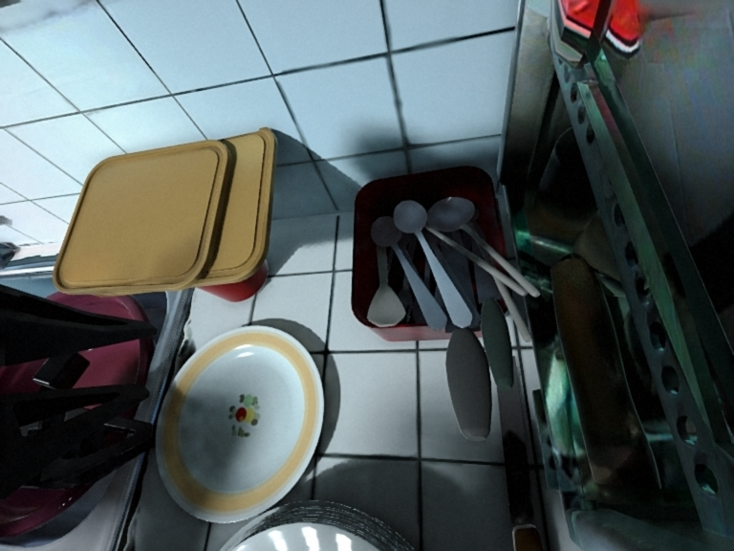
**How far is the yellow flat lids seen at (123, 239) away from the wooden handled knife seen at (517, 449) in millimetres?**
444 millimeters

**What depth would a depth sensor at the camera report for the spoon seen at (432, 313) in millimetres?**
329 millimeters

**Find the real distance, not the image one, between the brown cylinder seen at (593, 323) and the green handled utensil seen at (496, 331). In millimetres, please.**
78 millimeters

